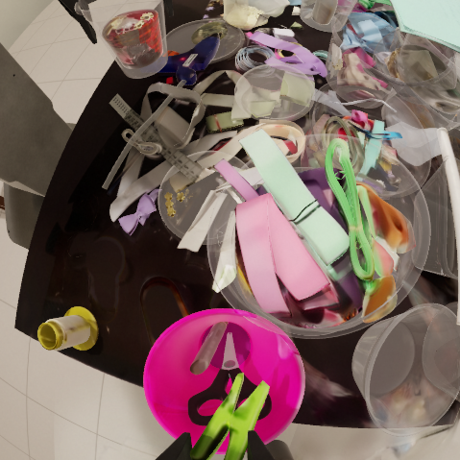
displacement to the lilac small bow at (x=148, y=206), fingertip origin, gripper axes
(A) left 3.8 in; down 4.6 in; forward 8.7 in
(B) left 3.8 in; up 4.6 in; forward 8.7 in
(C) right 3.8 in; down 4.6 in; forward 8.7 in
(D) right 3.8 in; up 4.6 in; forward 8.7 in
(B) left 3.8 in; up 4.6 in; forward 8.7 in
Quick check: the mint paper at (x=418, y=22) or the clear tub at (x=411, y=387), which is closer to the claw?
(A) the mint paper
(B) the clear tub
(B) the clear tub
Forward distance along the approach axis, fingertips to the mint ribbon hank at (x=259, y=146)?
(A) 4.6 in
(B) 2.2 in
(A) 4.6 in
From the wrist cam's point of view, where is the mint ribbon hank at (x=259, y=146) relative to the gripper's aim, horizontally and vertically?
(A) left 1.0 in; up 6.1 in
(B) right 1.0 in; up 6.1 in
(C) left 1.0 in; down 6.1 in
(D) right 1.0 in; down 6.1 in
(B) right 1.0 in; up 6.1 in
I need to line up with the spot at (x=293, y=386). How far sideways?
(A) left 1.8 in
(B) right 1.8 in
(B) right 1.8 in
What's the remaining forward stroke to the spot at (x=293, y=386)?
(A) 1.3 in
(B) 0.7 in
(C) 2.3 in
(C) 2.3 in
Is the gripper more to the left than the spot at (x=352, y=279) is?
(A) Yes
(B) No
(A) Yes
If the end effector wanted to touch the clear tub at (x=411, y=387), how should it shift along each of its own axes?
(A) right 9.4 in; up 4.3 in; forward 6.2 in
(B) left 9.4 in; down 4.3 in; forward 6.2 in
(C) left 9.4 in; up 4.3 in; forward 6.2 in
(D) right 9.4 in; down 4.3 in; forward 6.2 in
(D) right 9.4 in; down 4.3 in; forward 6.2 in
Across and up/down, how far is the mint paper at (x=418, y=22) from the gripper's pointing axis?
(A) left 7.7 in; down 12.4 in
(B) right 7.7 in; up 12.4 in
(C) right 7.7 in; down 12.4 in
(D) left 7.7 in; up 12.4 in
(B) right 7.7 in; up 12.4 in
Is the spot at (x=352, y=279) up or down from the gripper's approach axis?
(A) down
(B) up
(B) up
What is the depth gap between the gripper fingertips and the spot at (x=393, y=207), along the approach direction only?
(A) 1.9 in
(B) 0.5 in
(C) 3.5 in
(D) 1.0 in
(C) 3.5 in
